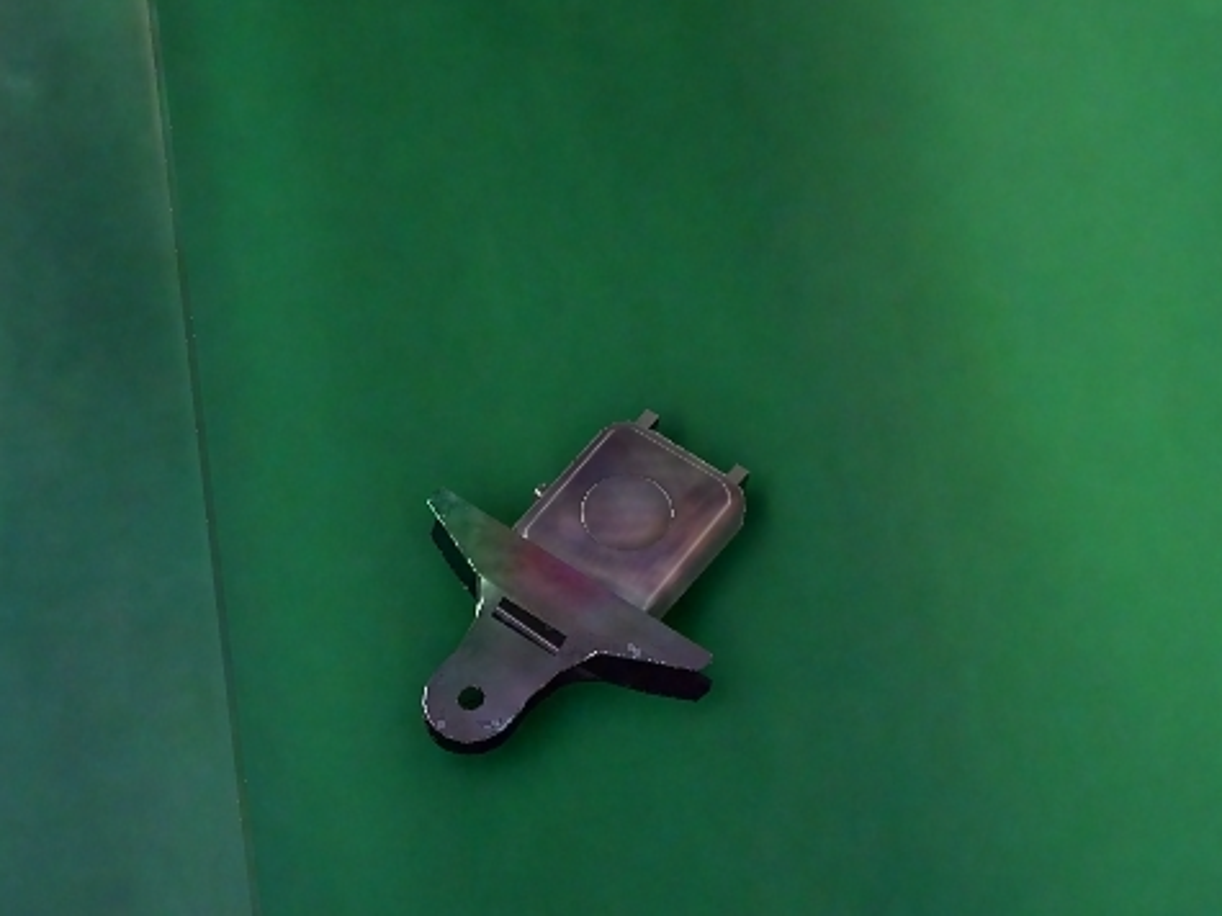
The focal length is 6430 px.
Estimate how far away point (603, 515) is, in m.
1.382
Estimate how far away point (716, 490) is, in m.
1.388
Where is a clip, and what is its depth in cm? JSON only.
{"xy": [590, 629], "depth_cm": 136.3}
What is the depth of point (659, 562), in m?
1.376
